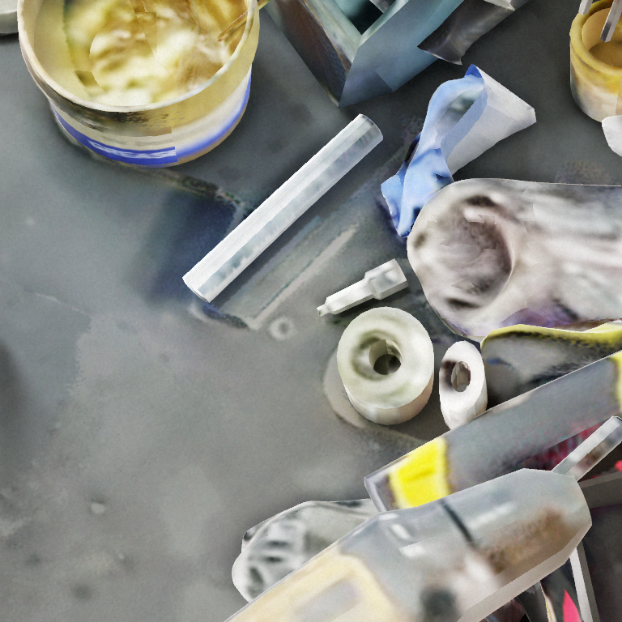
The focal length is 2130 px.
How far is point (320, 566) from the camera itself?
32.22 inches

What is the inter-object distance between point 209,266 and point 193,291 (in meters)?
0.019

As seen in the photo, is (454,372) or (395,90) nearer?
(454,372)

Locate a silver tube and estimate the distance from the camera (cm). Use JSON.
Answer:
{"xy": [298, 189], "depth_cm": 109.0}

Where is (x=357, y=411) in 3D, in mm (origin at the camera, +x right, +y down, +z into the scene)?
(23, 50, 1067)

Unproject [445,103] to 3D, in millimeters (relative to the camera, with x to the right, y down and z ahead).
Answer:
(67, -104, 1064)

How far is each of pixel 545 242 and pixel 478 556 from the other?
0.270 meters

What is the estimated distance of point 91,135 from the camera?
109.3cm

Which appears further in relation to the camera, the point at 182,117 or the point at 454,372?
the point at 182,117

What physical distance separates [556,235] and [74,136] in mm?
260

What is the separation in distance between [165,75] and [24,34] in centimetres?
8.5

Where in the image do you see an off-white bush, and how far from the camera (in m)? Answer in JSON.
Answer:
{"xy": [398, 391], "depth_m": 1.038}

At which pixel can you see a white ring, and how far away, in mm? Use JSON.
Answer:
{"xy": [463, 408], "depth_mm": 936}

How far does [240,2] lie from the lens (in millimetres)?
1108

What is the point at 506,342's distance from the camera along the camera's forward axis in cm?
96.2

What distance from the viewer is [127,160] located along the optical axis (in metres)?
1.112

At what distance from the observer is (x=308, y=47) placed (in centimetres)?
111.8

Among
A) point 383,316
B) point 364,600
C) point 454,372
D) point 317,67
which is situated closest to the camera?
point 364,600

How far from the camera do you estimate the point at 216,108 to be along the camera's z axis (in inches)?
42.50

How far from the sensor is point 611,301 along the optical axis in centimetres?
106.1

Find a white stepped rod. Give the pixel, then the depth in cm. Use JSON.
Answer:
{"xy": [375, 287], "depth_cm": 107.7}
